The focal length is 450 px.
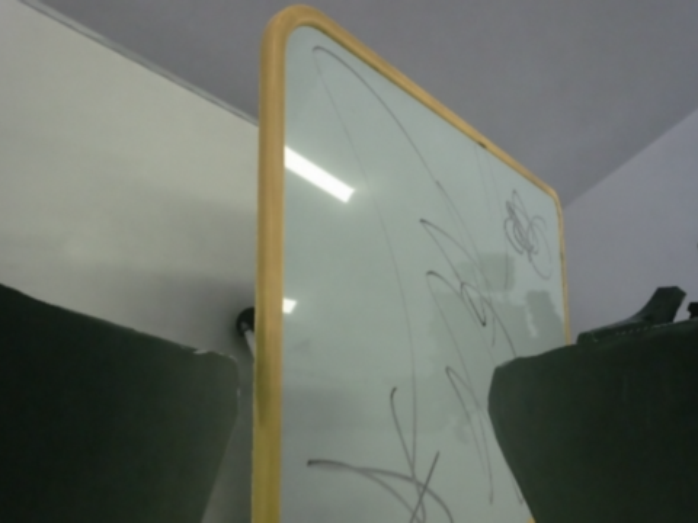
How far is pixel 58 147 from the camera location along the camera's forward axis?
22.4 centimetres

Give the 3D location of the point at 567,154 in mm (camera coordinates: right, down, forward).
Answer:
(309, -151, 643)

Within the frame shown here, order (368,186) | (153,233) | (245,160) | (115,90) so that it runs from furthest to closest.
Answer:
(245,160), (115,90), (153,233), (368,186)

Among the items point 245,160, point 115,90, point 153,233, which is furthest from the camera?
point 245,160

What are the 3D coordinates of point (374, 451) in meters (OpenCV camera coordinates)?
(0.008, 0.061, 0.146)

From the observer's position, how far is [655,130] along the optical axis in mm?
663

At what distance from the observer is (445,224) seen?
199 millimetres

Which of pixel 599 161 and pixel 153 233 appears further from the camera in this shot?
pixel 599 161

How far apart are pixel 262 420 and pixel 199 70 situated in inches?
14.03

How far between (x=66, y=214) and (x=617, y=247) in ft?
2.371

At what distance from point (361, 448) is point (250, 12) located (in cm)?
35.1

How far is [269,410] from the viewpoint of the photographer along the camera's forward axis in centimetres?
11.2

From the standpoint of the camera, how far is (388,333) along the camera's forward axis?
0.158 metres

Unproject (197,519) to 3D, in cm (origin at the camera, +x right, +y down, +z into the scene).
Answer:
(-2.4, 4.0, 7.0)

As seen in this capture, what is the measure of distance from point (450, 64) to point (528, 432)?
0.454m

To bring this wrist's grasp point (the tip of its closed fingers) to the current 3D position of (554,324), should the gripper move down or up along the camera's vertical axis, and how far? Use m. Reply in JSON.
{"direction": "down", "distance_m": 0.027}

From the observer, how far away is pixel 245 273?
26.3 cm

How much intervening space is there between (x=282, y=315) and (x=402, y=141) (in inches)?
3.60

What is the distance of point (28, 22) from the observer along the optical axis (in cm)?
26.7

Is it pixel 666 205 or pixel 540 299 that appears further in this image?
pixel 666 205

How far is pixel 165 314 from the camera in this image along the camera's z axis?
0.680 feet

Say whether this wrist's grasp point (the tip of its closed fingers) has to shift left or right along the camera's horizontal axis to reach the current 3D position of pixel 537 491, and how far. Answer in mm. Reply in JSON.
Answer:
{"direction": "right", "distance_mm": 27}

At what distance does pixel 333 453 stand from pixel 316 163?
0.085 metres

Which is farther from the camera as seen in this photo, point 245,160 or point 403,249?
point 245,160

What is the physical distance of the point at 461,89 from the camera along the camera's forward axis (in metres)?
0.491

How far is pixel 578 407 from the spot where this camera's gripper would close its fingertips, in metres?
0.040

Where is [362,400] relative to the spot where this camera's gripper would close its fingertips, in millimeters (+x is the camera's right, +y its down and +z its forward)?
(1, 26, 53)
